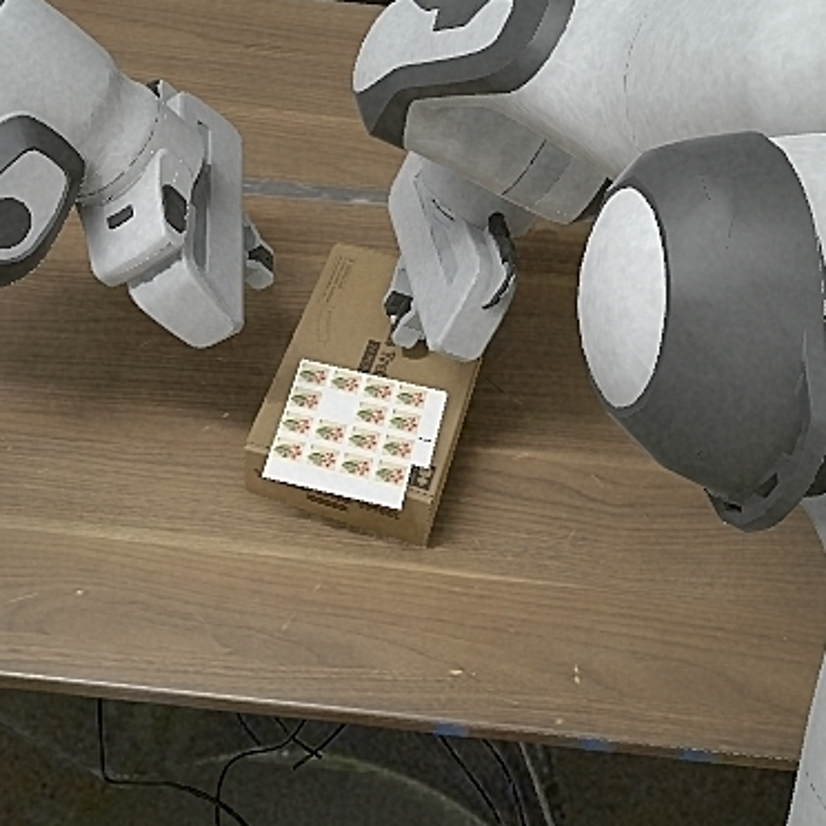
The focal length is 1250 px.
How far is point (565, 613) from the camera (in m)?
0.912
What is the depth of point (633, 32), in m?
0.512
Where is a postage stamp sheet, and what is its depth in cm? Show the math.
Position in the image: (325, 438)
Edge pixels: (282, 417), (432, 453)
Apparent size = sqrt((432 - 282)^2 + (453 - 417)^2) = 154 px
Physical size: about 11.2 cm
Distance from the camera = focal length * physical size / apparent size = 1250 * 11.2 / 154 = 90.9 cm
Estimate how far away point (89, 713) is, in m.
1.707
